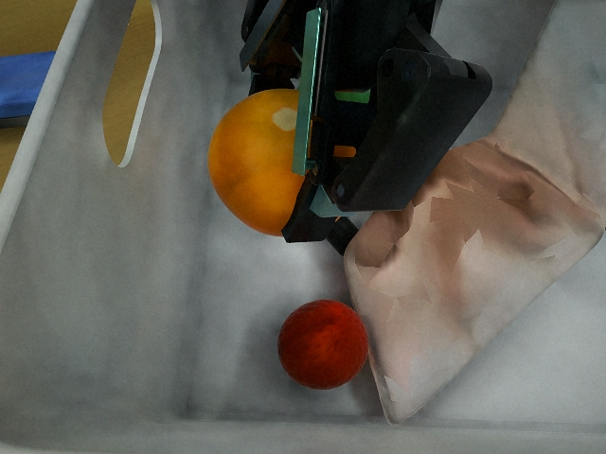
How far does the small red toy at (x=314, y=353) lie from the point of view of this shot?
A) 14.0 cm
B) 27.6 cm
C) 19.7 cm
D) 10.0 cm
C)
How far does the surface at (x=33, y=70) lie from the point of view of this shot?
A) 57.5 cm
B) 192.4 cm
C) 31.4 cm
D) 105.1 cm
C)
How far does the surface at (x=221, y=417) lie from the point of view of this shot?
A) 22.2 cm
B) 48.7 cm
A)
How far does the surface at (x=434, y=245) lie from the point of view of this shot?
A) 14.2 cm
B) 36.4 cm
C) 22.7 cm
C)
